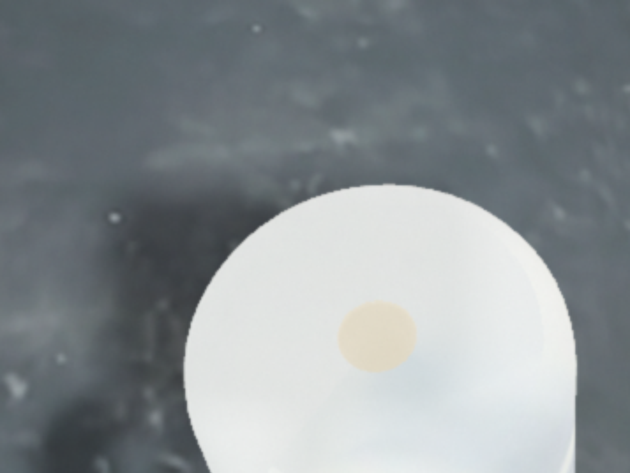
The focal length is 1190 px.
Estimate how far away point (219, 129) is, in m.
0.289
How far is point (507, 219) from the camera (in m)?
0.278
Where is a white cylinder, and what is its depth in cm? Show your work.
Position in the image: (435, 348)
Endpoints: (199, 445), (574, 445)
Size in the image = 574 − 199 = 375 px
Actual size ≈ 5.5 cm
Distance from the camera = focal length × actual size / size in the image = 1190 × 5.5 / 375 = 17.5 cm
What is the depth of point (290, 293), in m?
0.180
